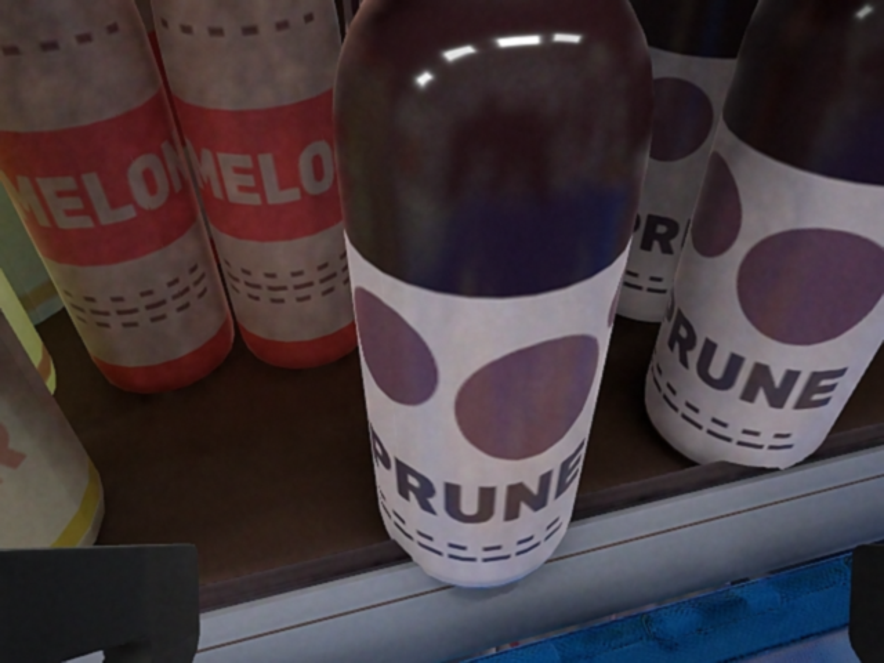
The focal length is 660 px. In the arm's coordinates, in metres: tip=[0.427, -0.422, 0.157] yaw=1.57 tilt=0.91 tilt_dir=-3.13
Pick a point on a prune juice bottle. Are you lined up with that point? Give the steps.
Prune juice bottle: pixel (460, 115)
Spot straight below the gripper: below the image
Gap right in the image ≈ -0.008 m
Gap up in the image ≈ 0.058 m
Image right, in the arm's axes = (cos(yaw), sin(yaw)) = (cos(1.57), sin(1.57)) = (0.001, 1.000)
Image up, in the arm's axes = (-sin(yaw), cos(yaw)) = (-1.000, 0.001)
Move = gap right × image right + gap up × image up = -0.008 × (0.001, 1.000) + 0.058 × (-1.000, 0.001) = (-0.058, -0.008) m
New position = tip + move = (0.427, -0.422) + (-0.058, -0.008) = (0.369, -0.430) m
Distance to move = √((-0.058)² + (-0.008)²) = 0.059 m
Lined up (within 0.02 m)? 0.059 ≥ 0.02, so no
